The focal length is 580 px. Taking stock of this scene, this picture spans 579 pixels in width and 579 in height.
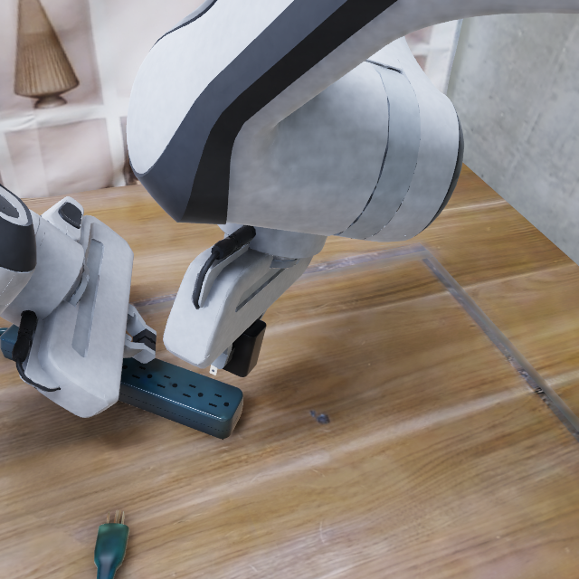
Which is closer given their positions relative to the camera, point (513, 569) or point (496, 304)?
point (513, 569)

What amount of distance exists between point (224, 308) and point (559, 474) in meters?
0.434

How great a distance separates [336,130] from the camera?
0.889 ft

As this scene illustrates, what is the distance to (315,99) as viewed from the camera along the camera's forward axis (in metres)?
0.266

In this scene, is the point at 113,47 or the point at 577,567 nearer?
the point at 577,567

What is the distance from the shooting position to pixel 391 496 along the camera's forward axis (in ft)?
1.853

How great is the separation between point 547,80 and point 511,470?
59.3 cm

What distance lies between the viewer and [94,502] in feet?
1.727

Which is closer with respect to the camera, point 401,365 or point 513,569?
point 513,569

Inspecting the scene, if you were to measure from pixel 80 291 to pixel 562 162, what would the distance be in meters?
0.727

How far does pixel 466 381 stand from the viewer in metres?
0.684

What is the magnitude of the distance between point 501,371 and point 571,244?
303 mm

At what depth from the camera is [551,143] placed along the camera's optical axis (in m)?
0.889

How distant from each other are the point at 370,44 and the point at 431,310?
0.616 meters

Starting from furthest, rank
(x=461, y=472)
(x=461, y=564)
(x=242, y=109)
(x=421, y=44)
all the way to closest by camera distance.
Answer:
1. (x=421, y=44)
2. (x=461, y=472)
3. (x=461, y=564)
4. (x=242, y=109)

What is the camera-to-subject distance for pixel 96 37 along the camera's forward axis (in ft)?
2.463

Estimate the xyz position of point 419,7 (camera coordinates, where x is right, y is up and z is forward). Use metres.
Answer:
(0.037, 0.080, 0.165)

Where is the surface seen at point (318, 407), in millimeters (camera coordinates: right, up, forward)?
(32, -128, 632)

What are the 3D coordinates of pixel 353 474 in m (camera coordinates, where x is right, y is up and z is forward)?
(0.063, -0.183, 0.577)

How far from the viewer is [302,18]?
0.181 m

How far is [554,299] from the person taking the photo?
0.814 metres

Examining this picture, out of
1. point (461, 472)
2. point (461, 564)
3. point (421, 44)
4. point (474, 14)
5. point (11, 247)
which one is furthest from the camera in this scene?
point (421, 44)

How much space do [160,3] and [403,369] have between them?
1.820ft
